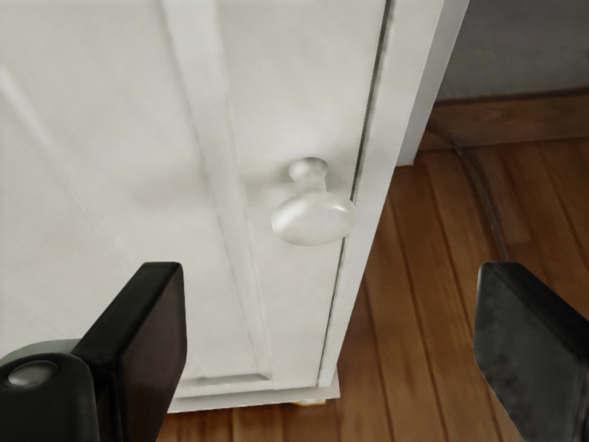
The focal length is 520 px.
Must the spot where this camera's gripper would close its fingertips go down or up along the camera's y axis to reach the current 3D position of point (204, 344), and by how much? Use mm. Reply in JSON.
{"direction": "down", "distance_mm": 72}

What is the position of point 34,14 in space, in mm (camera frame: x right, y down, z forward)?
(-62, -49, 124)

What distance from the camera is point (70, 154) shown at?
0.171 metres

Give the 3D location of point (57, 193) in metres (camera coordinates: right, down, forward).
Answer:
(-0.087, -0.010, 0.190)

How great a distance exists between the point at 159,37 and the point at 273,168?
0.058 meters

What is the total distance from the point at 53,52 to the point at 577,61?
902 millimetres

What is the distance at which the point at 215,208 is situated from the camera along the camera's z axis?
0.684 feet

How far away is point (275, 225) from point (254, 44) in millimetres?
57

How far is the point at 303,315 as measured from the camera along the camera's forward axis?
1.020 ft

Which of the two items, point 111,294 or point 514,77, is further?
point 514,77

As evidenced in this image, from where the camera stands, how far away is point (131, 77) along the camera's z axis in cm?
14.4

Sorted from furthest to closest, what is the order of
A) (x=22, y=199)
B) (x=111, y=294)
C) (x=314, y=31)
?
(x=111, y=294) > (x=22, y=199) > (x=314, y=31)

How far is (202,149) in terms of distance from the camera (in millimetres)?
173

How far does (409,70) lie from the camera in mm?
138

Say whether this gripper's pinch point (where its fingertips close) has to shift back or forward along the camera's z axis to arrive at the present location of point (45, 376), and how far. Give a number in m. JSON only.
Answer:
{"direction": "back", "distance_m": 0.051}

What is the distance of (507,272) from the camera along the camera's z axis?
9.3 centimetres

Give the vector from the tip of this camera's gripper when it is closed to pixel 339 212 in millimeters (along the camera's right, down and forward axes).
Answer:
(6, -19, 49)

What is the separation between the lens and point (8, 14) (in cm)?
12.3

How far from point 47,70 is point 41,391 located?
109 millimetres

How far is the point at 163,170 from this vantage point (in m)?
0.184

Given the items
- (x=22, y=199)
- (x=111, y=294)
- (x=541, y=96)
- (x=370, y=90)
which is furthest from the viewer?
(x=541, y=96)

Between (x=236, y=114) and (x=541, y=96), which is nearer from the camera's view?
(x=236, y=114)

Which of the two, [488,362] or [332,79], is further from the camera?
[332,79]

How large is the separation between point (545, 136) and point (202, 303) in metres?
0.653

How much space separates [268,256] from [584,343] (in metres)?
0.173

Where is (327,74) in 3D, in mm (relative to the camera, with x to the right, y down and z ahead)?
(9, -39, 139)

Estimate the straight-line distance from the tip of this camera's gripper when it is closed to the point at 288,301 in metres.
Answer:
0.182
